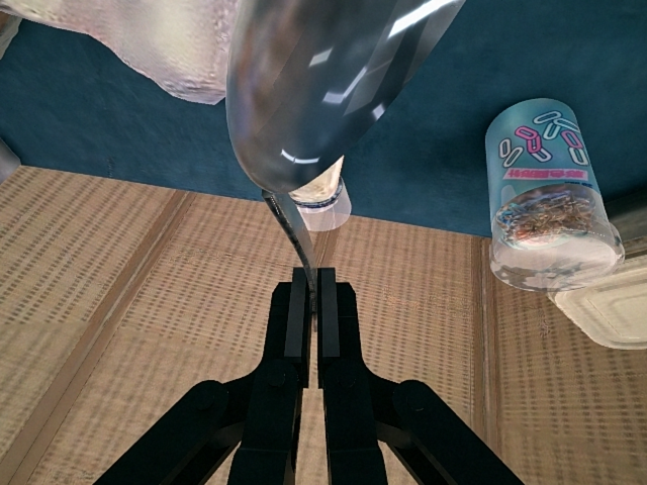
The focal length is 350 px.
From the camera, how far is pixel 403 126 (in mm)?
268

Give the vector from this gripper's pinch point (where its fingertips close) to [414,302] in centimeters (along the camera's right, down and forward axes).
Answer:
(27.1, 15.5, 89.0)

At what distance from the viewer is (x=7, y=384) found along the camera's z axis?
0.762 metres

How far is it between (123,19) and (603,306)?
0.383 metres

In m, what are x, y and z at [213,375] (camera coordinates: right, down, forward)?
(-0.273, 0.330, 0.868)

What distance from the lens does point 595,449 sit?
65.0 cm

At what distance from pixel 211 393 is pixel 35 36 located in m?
0.339

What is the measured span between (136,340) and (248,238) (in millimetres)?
412

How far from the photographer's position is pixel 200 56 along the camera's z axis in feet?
0.667

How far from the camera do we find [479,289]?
41.41 inches

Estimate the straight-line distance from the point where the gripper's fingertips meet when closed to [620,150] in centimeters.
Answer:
25.5

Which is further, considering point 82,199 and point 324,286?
point 82,199

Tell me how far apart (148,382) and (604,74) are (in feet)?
3.199

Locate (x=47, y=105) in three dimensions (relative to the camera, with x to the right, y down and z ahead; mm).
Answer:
(-265, -131, 335)

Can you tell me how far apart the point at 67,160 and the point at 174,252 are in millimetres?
689

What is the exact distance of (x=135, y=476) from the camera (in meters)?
0.080

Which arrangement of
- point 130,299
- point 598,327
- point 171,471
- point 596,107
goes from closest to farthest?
point 171,471 → point 596,107 → point 598,327 → point 130,299

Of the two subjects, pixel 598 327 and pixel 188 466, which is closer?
pixel 188 466

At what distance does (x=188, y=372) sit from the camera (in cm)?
86.7

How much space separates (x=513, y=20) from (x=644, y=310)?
230 millimetres

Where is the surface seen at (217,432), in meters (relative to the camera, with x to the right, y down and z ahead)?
(-0.028, 0.051, 0.093)

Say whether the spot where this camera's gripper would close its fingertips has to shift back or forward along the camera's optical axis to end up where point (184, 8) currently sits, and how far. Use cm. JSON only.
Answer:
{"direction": "forward", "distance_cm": 5.2}

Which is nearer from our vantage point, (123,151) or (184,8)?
(184,8)

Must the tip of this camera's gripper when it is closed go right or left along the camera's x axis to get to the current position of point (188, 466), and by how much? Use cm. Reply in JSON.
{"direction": "left", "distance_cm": 3.4}

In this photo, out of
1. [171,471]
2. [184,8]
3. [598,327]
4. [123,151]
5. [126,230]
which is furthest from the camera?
[126,230]

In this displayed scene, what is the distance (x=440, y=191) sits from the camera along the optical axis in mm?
312

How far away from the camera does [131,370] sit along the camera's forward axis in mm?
858
